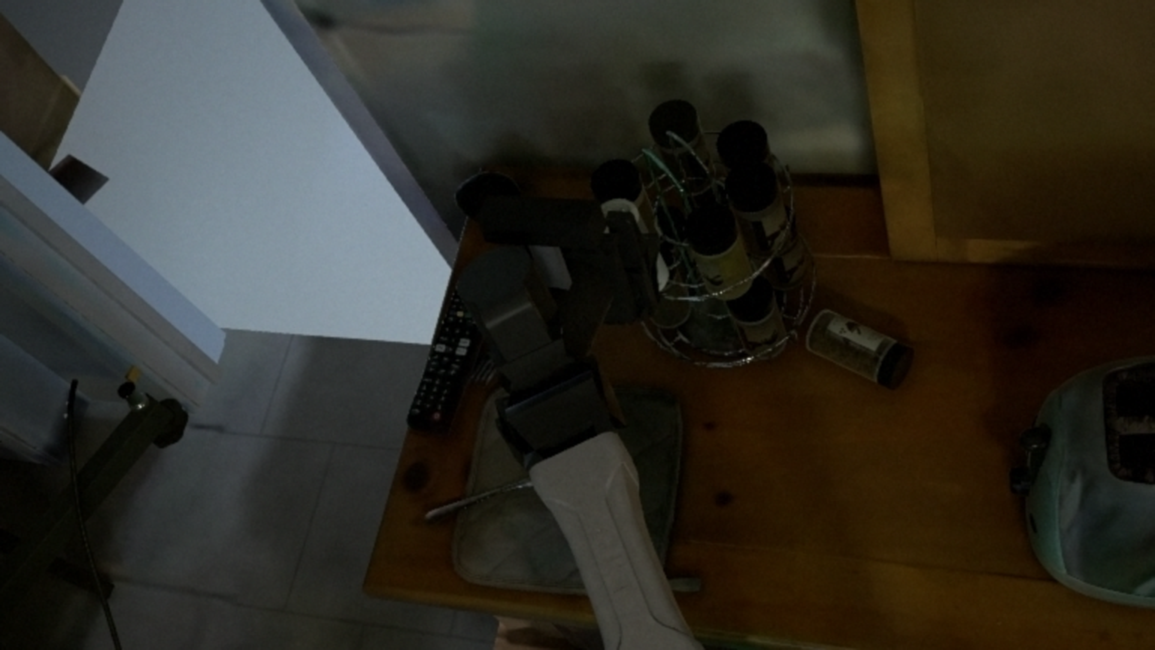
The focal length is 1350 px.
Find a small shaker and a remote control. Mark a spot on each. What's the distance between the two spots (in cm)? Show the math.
Small shaker: at (860, 348), depth ~ 123.9 cm
Remote control: at (424, 408), depth ~ 136.1 cm
Difference in the image plane ~ 41.9 cm
Depth difference = 136.1 - 123.9 = 12.2 cm
Total distance = sqrt(difference in the image plane**2 + depth difference**2) = sqrt(41.9**2 + 12.2**2) = 43.6 cm
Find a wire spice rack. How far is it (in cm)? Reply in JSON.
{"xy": [715, 337], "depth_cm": 132.7}
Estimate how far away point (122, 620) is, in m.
2.403
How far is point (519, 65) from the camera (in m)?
1.335
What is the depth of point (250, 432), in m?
2.515
